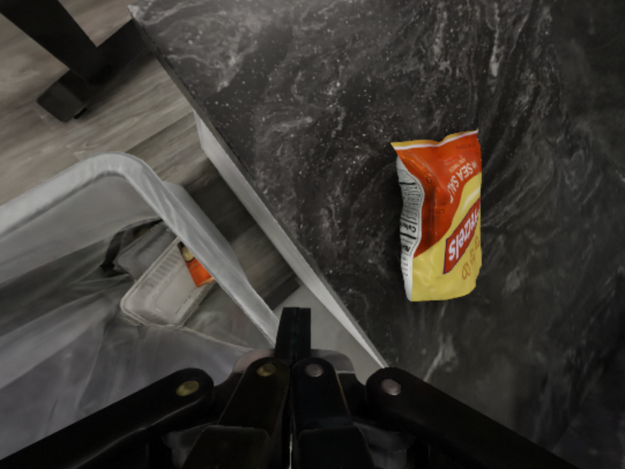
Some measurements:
| forward gap from the jaw tips along the gripper's pointing direction to the spot at pixel (513, 280) | 6.9 in |
| in-plane offset from the gripper's centerline to the chips packet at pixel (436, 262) | 4.0 in right and 0.2 in up |
| pre-approach fingertip alignment for the spot at pixel (580, 188) | 12.8 in right and 2.3 in up |
| forward reach from fingertips to the chips packet | 3.6 in |
| the spot at pixel (401, 99) left or right of hand | right |
